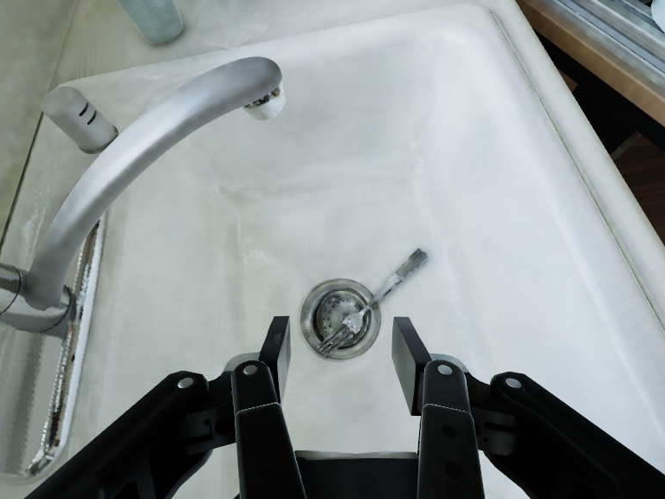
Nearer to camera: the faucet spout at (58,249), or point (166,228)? The faucet spout at (58,249), it seems.
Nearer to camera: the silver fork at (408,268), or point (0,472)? Point (0,472), it seems.
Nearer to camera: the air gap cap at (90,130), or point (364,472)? Point (364,472), it seems.
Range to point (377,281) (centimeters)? Roughly 47cm from the viewpoint.
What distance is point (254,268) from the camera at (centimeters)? That's 49cm.
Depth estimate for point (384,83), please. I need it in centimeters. Its depth is about 42cm.
